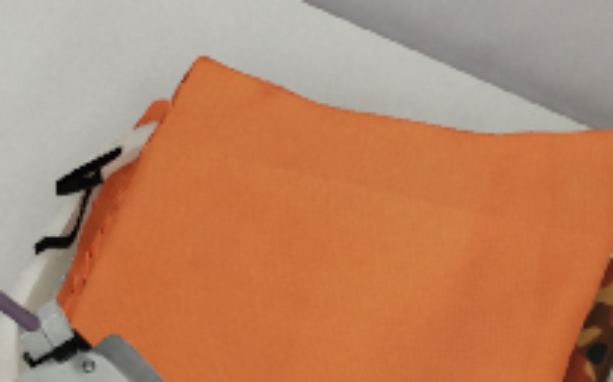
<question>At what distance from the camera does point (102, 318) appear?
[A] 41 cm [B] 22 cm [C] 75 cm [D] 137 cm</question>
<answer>D</answer>
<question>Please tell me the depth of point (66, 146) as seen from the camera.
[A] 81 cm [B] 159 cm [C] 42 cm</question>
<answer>B</answer>
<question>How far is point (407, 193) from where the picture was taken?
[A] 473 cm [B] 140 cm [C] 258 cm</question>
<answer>B</answer>
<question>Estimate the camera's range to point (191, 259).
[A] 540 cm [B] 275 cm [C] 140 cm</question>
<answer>C</answer>
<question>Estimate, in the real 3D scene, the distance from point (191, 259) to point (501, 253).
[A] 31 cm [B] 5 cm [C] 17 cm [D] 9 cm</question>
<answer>C</answer>
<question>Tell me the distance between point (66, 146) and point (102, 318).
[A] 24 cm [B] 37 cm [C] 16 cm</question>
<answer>A</answer>
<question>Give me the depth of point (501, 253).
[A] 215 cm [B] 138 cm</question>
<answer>B</answer>
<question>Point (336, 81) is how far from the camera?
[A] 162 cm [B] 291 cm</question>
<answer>A</answer>
